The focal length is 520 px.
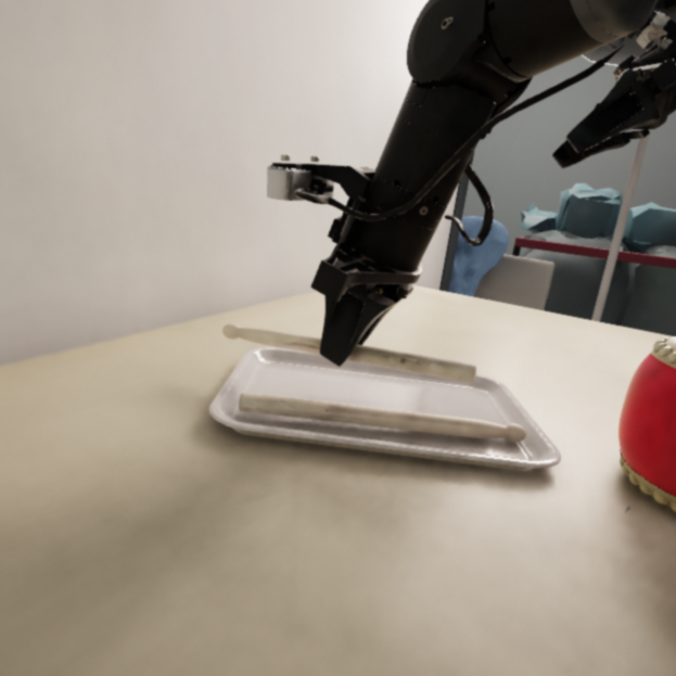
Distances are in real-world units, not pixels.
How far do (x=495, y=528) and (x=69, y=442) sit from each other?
270 mm

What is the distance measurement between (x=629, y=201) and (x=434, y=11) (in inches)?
60.75

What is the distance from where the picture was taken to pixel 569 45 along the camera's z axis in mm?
268

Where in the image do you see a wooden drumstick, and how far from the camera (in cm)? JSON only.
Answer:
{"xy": [383, 418], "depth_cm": 40.4}

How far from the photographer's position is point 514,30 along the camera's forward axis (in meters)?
0.276

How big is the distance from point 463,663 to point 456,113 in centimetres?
29.2

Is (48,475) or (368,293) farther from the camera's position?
(368,293)

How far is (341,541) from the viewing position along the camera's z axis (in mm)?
277

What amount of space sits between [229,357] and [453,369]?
0.824 feet

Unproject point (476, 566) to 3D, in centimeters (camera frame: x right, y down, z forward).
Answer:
(7.2, 11.8, 27.2)

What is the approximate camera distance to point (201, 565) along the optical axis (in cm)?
24.7

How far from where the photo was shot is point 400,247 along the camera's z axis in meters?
0.360

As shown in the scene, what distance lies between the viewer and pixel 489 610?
24.4cm

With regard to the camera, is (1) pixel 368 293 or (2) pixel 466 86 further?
(1) pixel 368 293

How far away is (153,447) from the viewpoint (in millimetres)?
345

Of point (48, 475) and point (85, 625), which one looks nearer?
point (85, 625)

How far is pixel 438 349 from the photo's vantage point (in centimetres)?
67.6

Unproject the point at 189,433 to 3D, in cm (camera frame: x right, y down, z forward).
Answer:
(-10.5, 6.8, 37.0)
